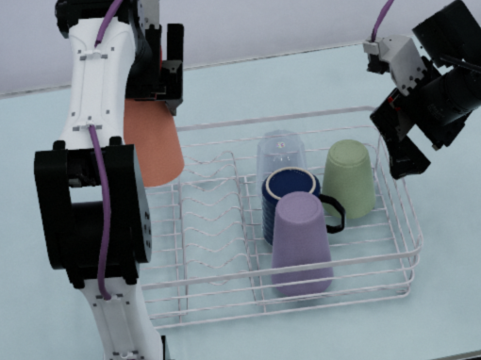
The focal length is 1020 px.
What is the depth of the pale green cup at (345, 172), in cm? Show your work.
Actual span: about 11.5 cm
Edge pixels: (341, 140), (352, 218)
Span in pixels = sqrt((352 - 341)^2 + (218 - 140)^2) = 79 px
Distance = focal length * actual span / span in pixels = 1020 * 11.5 / 79 = 148.5 cm
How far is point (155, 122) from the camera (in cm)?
130.6
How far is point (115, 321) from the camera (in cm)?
103.7
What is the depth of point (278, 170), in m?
1.442
